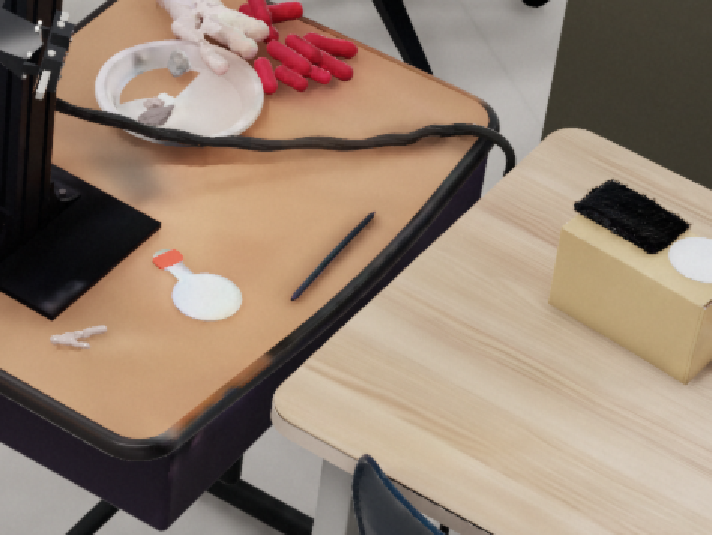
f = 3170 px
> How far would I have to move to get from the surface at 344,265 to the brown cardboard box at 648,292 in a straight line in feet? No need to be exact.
1ft.
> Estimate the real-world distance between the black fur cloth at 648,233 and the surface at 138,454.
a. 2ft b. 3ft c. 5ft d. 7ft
a. 2ft
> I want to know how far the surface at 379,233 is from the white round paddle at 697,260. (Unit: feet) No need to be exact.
1ft.
